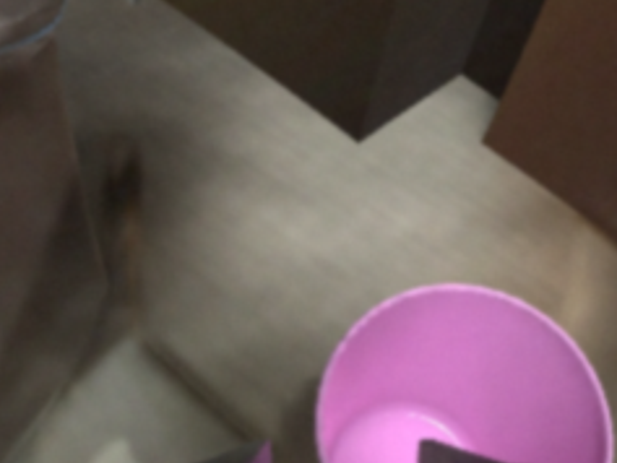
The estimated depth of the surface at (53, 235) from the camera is 16 cm.
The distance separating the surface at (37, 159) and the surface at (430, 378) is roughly 14 cm.
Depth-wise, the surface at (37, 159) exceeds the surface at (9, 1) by 3 cm.
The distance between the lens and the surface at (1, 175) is 12 cm.
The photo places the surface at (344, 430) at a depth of 19 cm.
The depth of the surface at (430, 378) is 19 cm.
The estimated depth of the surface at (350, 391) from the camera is 17 cm.
